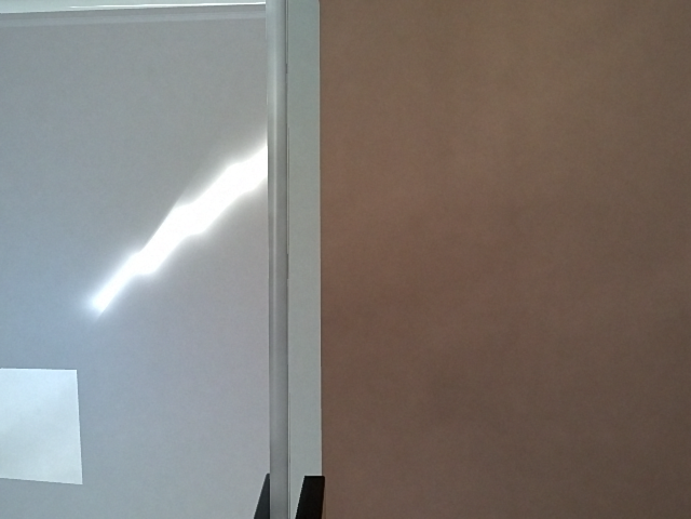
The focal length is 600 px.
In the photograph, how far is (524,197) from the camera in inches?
8.63

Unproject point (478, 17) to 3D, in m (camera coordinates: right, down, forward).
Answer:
(0.047, -0.086, 0.213)

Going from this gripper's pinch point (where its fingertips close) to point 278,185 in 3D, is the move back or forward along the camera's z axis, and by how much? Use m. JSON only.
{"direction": "back", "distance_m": 0.043}

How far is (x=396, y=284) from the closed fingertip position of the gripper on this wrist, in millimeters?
98

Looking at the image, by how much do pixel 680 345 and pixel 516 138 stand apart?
0.316ft

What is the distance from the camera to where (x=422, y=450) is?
235 mm

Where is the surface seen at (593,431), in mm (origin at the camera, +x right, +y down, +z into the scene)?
(94, 65, 227)

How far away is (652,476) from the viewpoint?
8.91 inches

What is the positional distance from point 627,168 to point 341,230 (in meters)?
0.105

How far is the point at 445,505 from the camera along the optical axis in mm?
237

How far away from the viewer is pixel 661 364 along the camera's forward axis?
0.221 meters

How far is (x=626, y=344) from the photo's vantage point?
0.221 meters

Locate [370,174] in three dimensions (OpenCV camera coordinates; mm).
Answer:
(9, -32, 224)

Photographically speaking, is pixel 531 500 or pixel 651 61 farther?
pixel 531 500

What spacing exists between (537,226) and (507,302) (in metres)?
0.030

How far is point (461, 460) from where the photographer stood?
234 millimetres

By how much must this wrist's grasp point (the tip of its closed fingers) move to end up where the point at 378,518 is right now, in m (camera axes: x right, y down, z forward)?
(0.025, 0.039, 0.087)

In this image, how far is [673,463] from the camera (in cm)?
22.5

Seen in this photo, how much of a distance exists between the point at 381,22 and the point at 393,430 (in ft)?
0.506

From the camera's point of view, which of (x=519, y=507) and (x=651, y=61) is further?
(x=519, y=507)

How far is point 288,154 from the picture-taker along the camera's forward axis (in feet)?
0.366

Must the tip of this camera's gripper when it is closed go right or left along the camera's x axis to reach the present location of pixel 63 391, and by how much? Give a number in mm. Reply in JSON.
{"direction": "left", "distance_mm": 94}

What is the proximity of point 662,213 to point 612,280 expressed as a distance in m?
0.029
